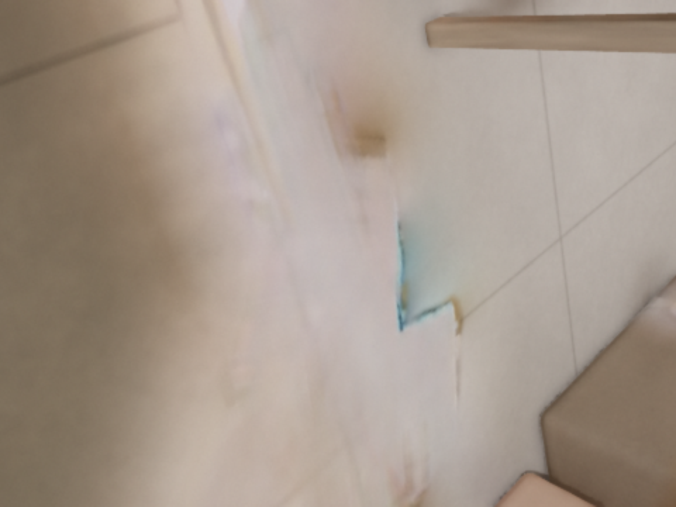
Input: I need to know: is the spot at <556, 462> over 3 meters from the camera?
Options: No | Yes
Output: No
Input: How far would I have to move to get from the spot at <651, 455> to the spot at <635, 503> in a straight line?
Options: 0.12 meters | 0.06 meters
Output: 0.12 meters
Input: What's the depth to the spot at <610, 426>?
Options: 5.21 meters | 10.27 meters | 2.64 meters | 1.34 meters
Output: 1.34 meters
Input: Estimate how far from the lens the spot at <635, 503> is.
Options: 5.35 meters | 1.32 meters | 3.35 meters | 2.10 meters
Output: 1.32 meters
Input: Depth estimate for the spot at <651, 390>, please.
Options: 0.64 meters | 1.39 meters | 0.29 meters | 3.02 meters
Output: 1.39 meters
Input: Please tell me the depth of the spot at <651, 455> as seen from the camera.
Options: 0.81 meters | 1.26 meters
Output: 1.26 meters
